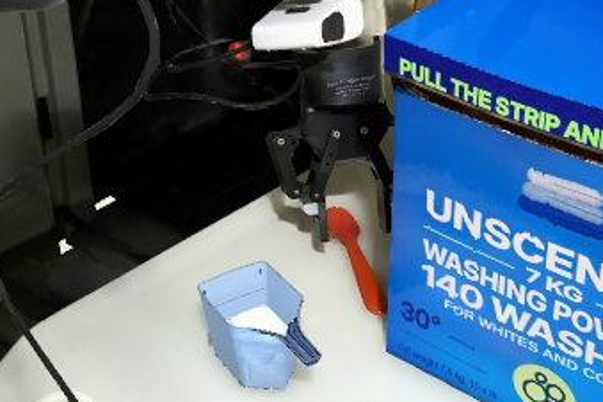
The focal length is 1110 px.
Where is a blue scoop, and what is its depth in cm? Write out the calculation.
Location: (264, 321)
Edge pixels: (240, 267), (279, 389)
Size in the image = sqrt((279 - 240)^2 + (389 - 267)^2) = 128 px
Real size: about 10.5 cm
Distance = focal length * real size / size in the image = 1110 * 10.5 / 128 = 91.1 cm
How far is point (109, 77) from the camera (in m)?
2.47
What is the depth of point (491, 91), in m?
0.71
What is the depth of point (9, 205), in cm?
232.5
